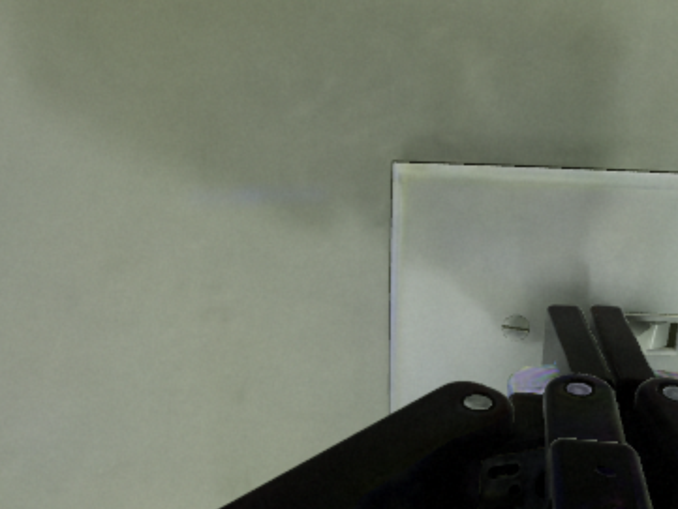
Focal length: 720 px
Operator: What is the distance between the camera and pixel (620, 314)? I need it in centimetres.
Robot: 15.3
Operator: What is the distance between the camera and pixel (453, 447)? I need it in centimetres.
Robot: 10.6
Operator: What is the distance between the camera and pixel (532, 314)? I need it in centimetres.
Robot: 17.3
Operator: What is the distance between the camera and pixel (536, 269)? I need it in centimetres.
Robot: 16.8
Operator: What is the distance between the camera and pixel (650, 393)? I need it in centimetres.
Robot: 11.6
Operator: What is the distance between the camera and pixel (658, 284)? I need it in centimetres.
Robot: 16.4
